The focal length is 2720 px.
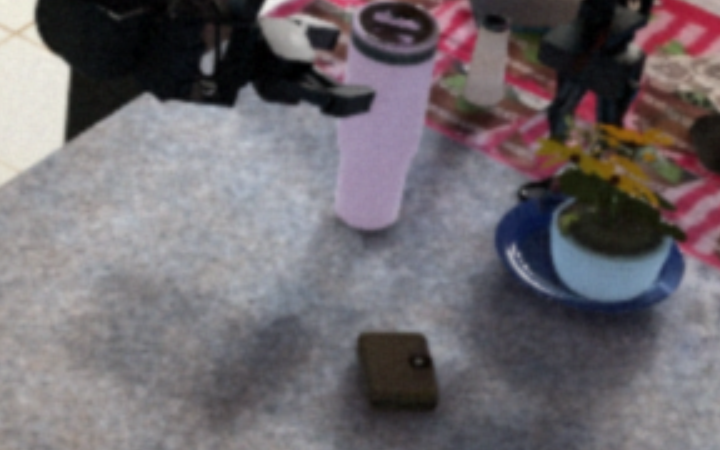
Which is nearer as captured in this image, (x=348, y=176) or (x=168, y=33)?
(x=168, y=33)

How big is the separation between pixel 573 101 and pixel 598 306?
282 millimetres

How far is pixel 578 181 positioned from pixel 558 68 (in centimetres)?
13.0

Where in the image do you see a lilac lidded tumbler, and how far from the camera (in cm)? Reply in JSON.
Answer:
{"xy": [371, 166], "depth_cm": 280.2}

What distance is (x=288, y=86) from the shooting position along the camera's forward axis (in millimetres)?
2688

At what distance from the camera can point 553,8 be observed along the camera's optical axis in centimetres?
325.9

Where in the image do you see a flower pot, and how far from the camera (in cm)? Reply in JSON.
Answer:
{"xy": [598, 266], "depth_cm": 274.7}

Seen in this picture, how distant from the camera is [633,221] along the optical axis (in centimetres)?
278.2

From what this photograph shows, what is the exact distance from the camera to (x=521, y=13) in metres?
3.239

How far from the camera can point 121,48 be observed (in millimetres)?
2659

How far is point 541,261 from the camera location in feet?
9.349

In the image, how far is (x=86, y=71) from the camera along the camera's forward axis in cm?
266.5

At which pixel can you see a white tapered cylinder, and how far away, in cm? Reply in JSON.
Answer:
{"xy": [496, 48], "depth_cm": 303.7}

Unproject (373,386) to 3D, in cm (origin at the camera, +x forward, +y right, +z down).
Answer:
(261.6, 1.3, 15.5)

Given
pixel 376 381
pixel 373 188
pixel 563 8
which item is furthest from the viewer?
pixel 563 8

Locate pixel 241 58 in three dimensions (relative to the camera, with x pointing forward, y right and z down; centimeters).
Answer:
(268.7, -11.7, -16.4)

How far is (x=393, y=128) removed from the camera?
2.771 metres

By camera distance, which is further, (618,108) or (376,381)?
(618,108)

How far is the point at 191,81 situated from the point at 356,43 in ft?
0.569

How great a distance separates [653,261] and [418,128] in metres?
0.277
